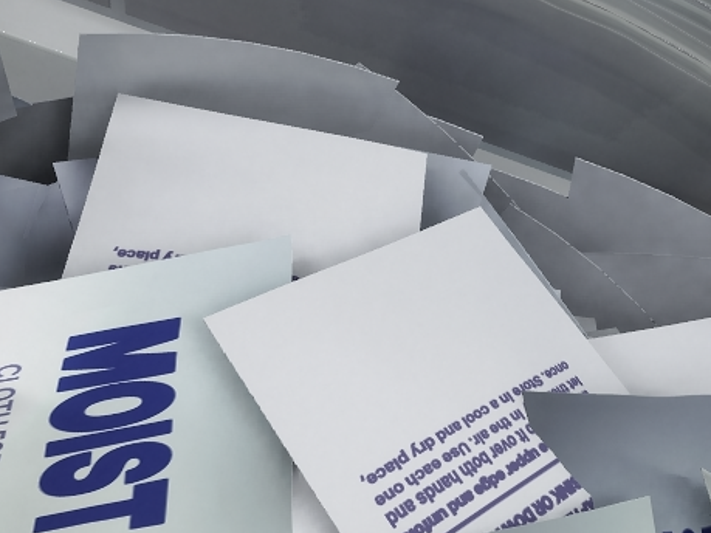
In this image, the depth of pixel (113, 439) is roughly 11.2 centimetres.
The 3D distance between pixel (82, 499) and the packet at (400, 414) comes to 4.0 centimetres.
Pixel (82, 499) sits 10.7 centimetres from the camera.
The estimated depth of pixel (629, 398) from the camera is 12.8 centimetres.
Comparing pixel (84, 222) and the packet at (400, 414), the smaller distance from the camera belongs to the packet at (400, 414).
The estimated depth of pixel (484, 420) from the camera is 12.1 centimetres.
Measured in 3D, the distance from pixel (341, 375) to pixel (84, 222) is 4.8 centimetres.
